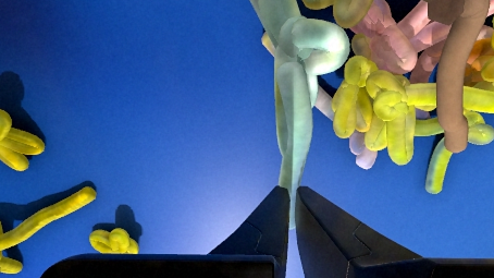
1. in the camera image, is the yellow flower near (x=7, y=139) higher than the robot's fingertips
yes
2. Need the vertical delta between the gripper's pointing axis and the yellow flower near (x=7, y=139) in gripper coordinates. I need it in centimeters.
up: 1.0
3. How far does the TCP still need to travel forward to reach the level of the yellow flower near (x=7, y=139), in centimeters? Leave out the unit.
3.7
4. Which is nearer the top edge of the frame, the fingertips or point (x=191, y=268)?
the fingertips
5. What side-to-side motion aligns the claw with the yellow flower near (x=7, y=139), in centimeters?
left: 12.9
